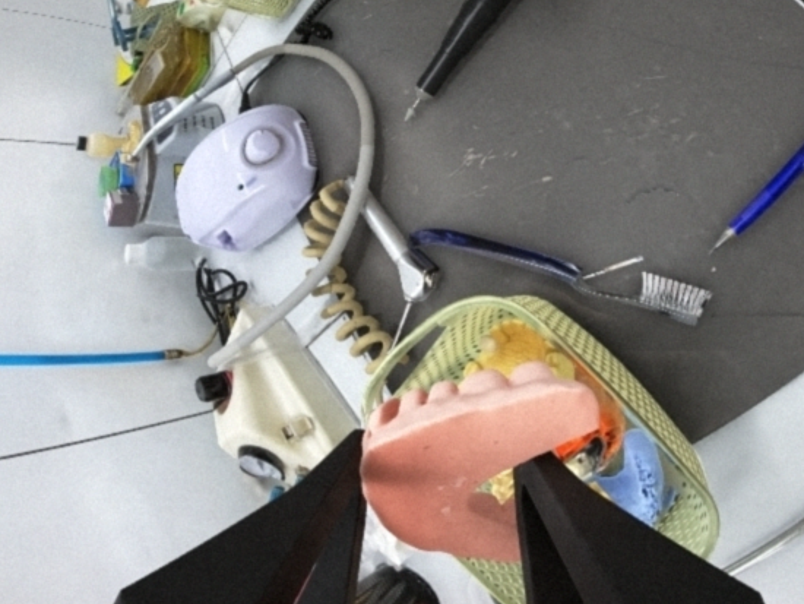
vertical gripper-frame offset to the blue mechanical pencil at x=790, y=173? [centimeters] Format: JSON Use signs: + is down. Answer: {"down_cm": -7.3}
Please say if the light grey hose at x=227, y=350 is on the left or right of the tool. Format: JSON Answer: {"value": "left"}
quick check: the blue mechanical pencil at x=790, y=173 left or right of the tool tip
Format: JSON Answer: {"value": "right"}
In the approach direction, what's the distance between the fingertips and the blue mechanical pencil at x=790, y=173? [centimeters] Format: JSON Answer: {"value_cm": 9.2}
